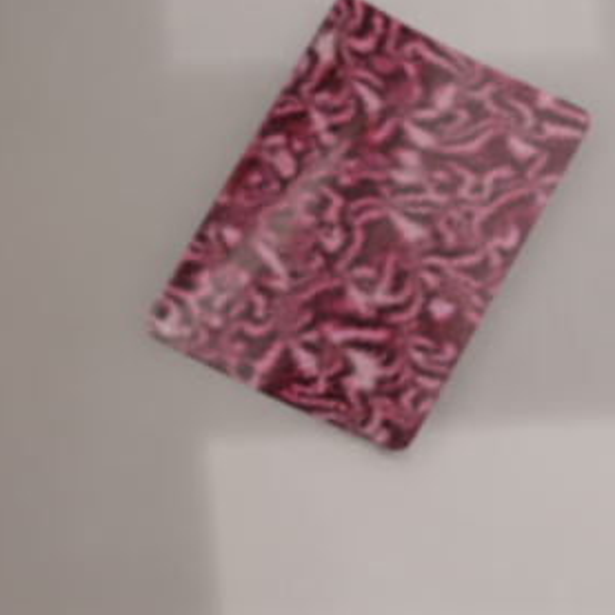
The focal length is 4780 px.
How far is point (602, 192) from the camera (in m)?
0.930
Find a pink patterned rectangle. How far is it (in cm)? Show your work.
Location: (311, 209)
Edges: (242, 153), (494, 295)
Apparent size = √((494 - 242)² + (295 - 153)²) = 289 px
Actual size ≈ 5.6 cm
Depth = focal length · actual size / apparent size = 4780 · 5.6 / 289 = 92.6 cm
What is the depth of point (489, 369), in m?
0.907
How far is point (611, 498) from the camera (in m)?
0.897
